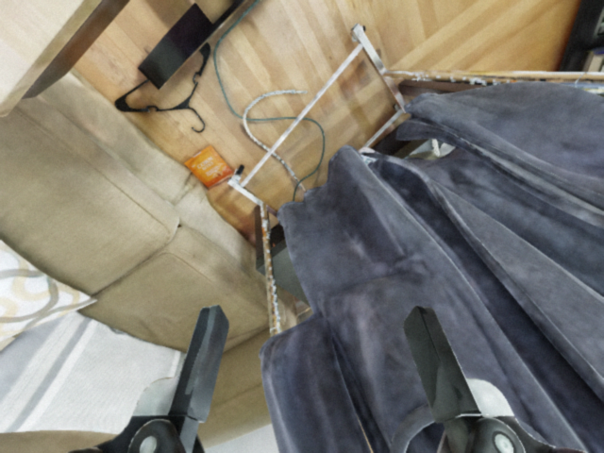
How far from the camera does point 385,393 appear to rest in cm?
16.6

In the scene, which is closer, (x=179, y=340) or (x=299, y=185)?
(x=179, y=340)

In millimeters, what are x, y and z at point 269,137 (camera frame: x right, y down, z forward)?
(-143, -391, 1008)

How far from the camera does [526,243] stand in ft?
0.796

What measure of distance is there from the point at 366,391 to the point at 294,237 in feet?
0.802

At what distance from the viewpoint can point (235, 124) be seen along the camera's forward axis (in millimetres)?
954

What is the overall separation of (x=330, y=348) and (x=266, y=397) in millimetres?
112

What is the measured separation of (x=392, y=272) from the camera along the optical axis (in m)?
0.272

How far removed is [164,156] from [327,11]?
31.89 inches

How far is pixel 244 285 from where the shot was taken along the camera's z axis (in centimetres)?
88.2

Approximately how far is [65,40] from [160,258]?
0.576 m

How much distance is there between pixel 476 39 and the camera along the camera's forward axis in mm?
948

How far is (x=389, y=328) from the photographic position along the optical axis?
182mm

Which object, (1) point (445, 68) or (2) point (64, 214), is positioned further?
(1) point (445, 68)

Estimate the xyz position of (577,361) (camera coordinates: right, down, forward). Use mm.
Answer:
(202, 99, 169)

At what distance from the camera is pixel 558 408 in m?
0.172
